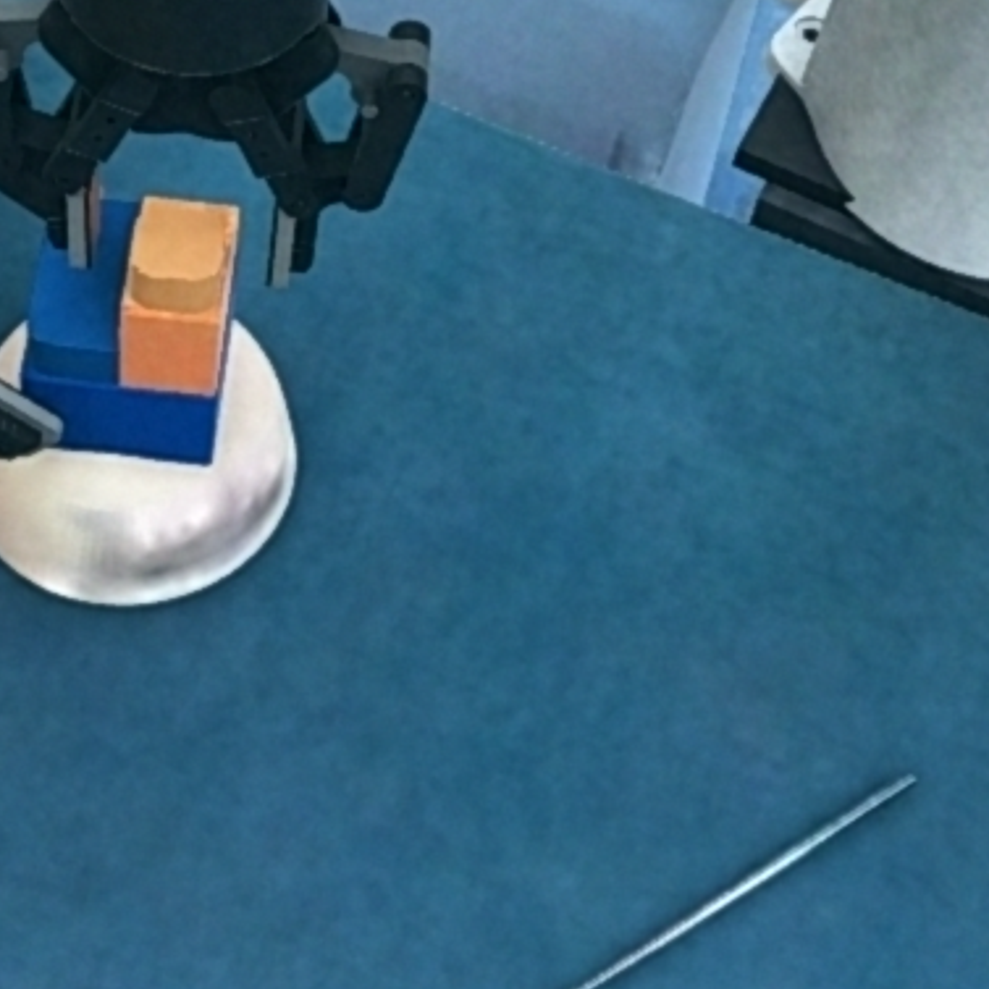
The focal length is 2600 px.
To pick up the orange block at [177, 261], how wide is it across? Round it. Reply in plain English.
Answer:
Looks like 0.03 meters.
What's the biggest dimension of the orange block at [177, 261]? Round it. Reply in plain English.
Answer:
I make the orange block at [177, 261] about 0.06 meters.
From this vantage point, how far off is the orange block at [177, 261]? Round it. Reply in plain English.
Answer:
About 0.79 meters from the camera.
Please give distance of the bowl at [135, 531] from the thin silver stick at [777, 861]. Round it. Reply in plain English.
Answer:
Estimated: 0.24 meters.
